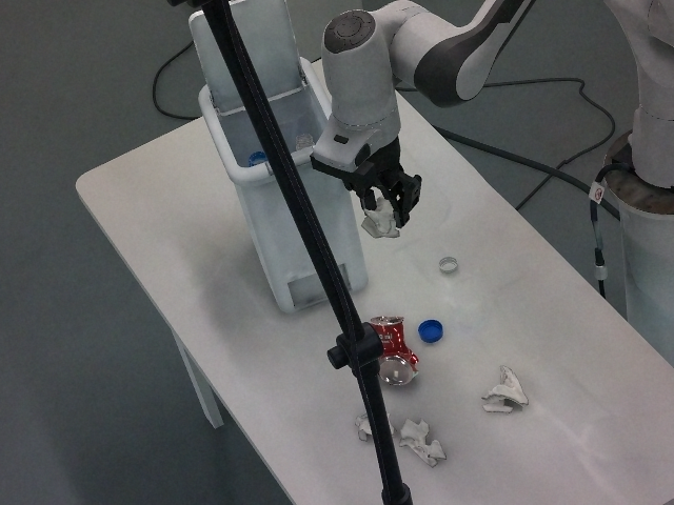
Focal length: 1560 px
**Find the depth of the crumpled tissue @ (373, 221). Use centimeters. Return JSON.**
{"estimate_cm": 223}

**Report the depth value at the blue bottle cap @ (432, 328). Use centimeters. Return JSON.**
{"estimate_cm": 251}

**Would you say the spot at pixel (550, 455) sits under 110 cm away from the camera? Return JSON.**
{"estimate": false}

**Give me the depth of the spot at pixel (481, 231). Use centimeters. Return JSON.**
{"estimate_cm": 265}

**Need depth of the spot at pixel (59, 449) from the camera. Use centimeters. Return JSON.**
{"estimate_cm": 345}

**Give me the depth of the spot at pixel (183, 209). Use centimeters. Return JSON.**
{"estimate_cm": 281}

